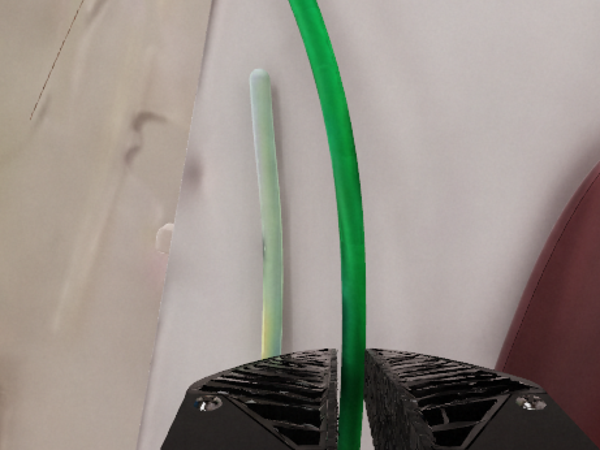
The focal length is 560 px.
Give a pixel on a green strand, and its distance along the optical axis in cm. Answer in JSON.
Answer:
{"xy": [350, 321], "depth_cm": 13.8}

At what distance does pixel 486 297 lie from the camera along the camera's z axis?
0.597 ft

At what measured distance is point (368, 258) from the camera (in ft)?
0.593

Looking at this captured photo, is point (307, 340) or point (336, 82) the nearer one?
point (336, 82)

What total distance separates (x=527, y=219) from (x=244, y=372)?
0.110 meters

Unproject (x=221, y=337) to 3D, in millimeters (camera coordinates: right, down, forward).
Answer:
(-26, 37, 186)

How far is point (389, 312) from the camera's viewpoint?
0.602ft

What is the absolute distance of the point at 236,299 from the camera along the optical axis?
184mm

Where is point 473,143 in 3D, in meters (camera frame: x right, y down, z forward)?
(0.054, -0.025, 0.174)

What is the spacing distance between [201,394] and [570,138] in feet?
0.453

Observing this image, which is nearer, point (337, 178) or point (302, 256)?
point (337, 178)

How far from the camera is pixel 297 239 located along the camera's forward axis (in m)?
0.180

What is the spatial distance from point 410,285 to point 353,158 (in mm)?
64

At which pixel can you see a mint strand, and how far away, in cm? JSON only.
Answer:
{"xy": [273, 342], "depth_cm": 17.9}

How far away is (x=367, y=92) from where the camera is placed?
0.565ft

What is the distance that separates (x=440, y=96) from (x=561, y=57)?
0.038 m

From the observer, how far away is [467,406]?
9.4 cm

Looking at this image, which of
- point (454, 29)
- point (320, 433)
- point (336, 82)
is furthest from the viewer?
point (454, 29)

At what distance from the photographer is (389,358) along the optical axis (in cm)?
12.5
